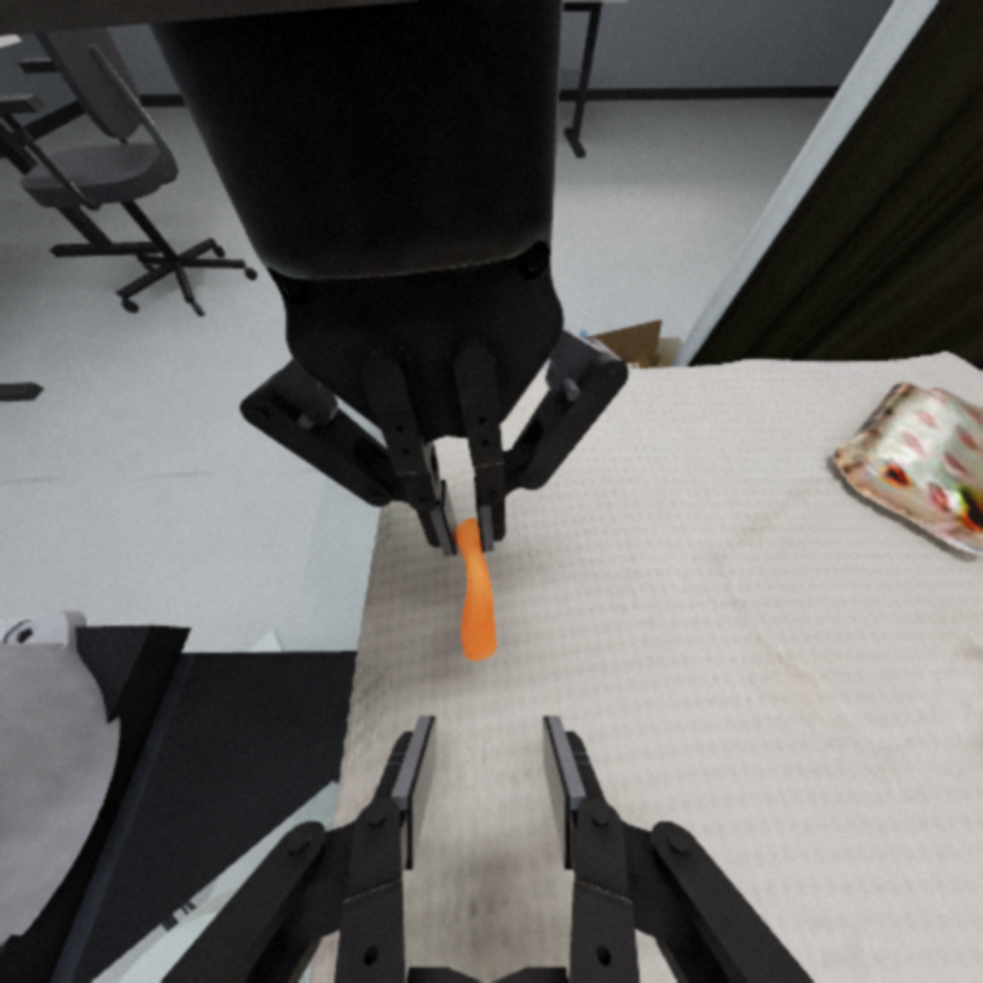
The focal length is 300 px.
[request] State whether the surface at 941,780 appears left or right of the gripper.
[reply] right
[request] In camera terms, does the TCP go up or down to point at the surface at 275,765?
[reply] down
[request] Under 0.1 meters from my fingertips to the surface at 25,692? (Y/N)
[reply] N
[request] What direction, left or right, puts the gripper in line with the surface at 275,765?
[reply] left
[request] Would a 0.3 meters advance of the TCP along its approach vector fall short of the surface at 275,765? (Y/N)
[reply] N
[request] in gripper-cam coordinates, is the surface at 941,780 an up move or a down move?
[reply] down
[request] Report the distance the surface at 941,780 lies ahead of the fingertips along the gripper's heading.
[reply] 0.047 meters
